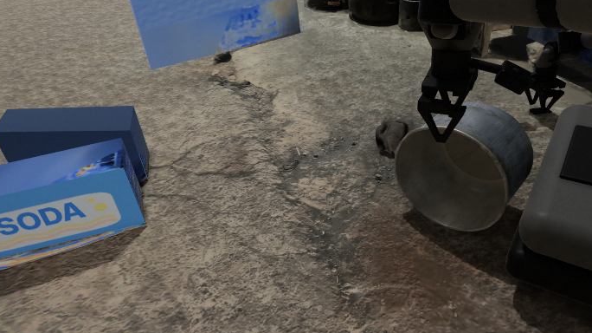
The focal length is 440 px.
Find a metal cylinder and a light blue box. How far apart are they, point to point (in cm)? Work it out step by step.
Metal cylinder: at (441, 179), depth ≈ 111.5 cm
Light blue box: at (91, 182), depth ≈ 106.2 cm
Offset across the image ≈ 86.5 cm
Depth offset = 111.5 − 106.2 = 5.3 cm
Total distance = √(offset across the image² + depth offset²) = √(86.5² + 5.3²) = 86.7 cm
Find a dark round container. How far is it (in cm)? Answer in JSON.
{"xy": [383, 8], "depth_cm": 208.4}
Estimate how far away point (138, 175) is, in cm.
131.2
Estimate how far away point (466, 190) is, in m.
1.098
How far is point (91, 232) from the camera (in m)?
1.136
